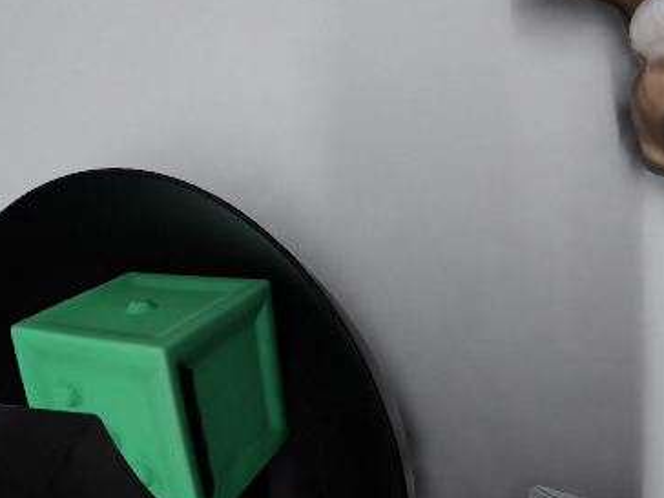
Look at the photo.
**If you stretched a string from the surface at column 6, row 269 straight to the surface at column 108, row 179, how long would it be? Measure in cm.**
6.0 cm

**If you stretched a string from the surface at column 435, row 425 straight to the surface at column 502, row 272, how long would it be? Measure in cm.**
5.2 cm

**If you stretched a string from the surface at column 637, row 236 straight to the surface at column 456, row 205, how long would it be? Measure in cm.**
5.7 cm

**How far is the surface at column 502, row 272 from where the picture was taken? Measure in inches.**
7.3 in

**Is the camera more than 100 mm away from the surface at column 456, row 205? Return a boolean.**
true

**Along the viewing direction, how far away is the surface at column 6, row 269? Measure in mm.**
189 mm

